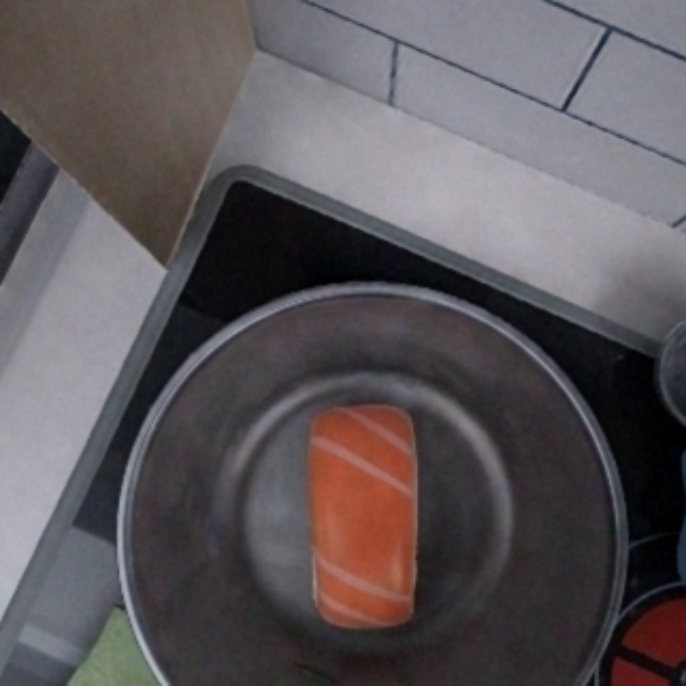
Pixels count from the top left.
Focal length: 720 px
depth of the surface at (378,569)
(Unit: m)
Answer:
0.182 m.
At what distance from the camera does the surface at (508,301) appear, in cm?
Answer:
That's 22.3 cm.
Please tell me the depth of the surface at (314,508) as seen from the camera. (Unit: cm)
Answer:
I'd say 18.6 cm.
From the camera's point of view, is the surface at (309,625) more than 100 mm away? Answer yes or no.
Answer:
Yes.
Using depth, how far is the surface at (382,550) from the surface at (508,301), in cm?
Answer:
8.8 cm or so.
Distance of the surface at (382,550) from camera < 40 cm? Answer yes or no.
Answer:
Yes.
